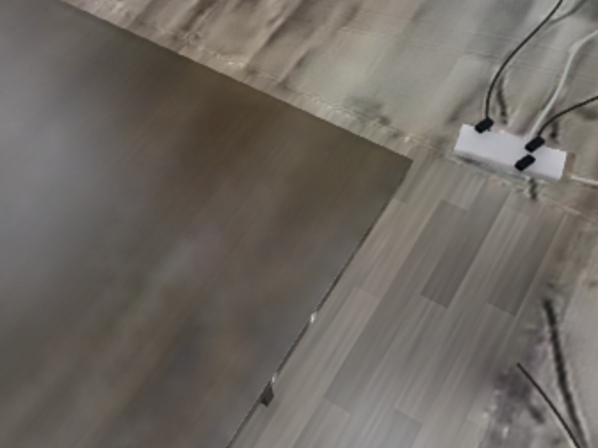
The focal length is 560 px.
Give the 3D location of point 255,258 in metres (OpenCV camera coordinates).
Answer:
(-0.037, 0.028, 0.458)

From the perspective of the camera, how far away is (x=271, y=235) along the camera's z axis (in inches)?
18.57

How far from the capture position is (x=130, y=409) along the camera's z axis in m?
0.378

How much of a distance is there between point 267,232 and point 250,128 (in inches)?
4.48

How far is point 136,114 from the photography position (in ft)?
1.749

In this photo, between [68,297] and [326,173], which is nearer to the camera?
[68,297]

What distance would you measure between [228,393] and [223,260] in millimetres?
112

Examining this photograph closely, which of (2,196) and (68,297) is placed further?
(2,196)

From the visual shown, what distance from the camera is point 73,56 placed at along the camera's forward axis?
0.570 meters

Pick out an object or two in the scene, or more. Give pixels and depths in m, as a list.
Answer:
- power strip [534, 160]: 1.506 m

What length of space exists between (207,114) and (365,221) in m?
0.182

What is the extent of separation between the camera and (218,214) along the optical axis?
479 millimetres

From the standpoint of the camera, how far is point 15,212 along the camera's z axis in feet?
1.512

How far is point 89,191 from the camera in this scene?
18.90 inches

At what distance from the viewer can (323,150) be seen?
0.527 metres

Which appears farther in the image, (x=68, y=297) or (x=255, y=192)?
(x=255, y=192)

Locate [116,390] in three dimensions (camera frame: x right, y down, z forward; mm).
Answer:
(-133, 121, 385)

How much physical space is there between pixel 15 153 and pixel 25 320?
173mm
